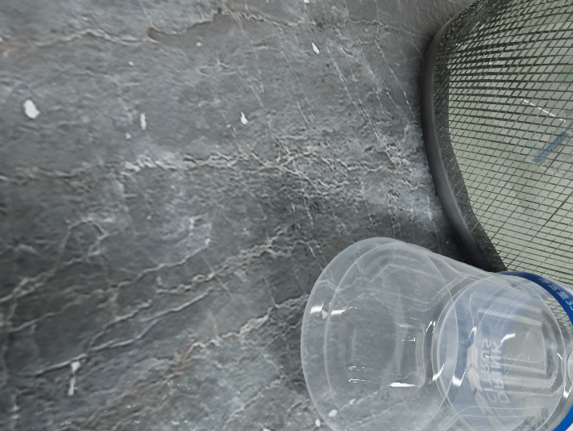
Please estimate how far the mesh bin at <436, 102> lies from the point at <287, 221>.
[A] 0.119 m [B] 0.083 m
A
Please estimate how far the point at <103, 303> lies from the point at <282, 10>.
[A] 0.146 m [B] 0.084 m [C] 0.048 m [D] 0.253 m
A
Please estimate how far the point at <338, 31> lies from the point at <205, 322>.
[A] 0.151 m [B] 0.313 m
A
Please estimate how far the point at <130, 300> lies from the point at <113, 236>. (in meters)
0.020 m
Report the depth value at the mesh bin at <436, 102>.
[A] 2.069 m [B] 1.036 m [C] 0.518 m [D] 0.260 m
D
